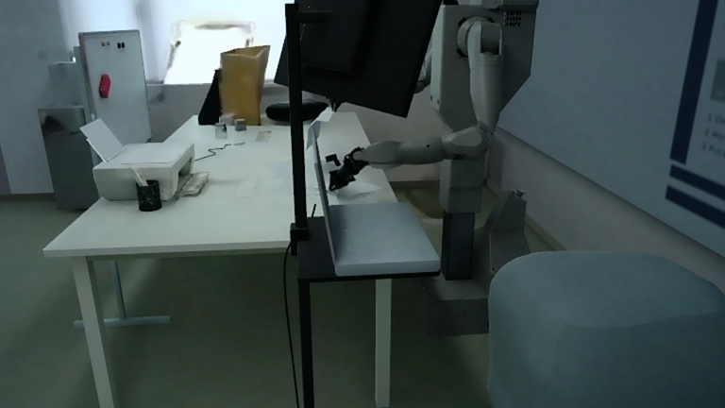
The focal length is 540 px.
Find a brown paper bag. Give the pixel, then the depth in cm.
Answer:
(235, 105), 356.4 cm

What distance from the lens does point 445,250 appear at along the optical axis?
102.05 inches

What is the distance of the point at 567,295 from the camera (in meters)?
1.606

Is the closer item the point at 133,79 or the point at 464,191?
the point at 464,191

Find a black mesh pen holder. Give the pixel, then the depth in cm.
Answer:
(144,206), 202.6 cm

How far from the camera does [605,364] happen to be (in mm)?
1513

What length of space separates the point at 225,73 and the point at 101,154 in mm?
1503

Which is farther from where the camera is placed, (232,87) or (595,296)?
(232,87)

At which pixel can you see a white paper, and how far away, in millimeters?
(104, 133), 2252 millimeters

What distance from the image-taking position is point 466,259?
256.6 cm

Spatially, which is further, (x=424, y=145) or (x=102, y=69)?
(x=102, y=69)

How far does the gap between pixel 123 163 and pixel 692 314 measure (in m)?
2.012

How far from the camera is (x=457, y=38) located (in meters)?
2.195

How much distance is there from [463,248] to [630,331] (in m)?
1.077

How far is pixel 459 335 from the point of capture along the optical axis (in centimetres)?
247.8

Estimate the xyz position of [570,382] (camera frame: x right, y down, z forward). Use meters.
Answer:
(0.584, 0.499, 1.526)

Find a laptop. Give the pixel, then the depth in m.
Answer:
(377, 244), 1.344 m

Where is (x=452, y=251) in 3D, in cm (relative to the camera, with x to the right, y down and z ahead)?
(42.2, 22.3, 254.5)

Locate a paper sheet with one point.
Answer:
[354, 185]

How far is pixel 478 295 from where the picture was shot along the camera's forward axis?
96.62 inches

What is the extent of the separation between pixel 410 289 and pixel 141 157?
4.807 feet

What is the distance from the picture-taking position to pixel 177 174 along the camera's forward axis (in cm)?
215.2

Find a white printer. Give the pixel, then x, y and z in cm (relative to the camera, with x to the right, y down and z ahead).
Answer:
(114, 189), at (-94.9, -5.6, 208.5)
